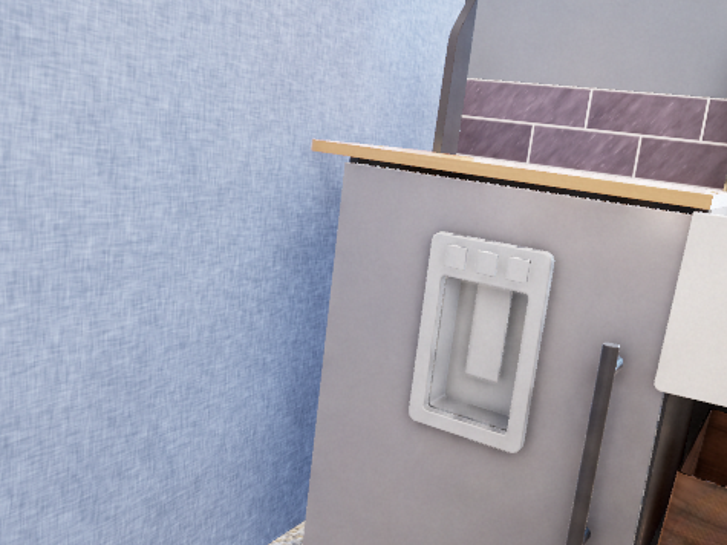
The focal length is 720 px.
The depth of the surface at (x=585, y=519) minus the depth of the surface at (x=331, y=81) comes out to -8.8 in.
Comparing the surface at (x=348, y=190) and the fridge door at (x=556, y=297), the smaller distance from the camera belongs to the fridge door at (x=556, y=297).
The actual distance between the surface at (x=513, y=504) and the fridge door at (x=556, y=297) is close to 7.9 in.
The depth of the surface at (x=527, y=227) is 24.8 in.
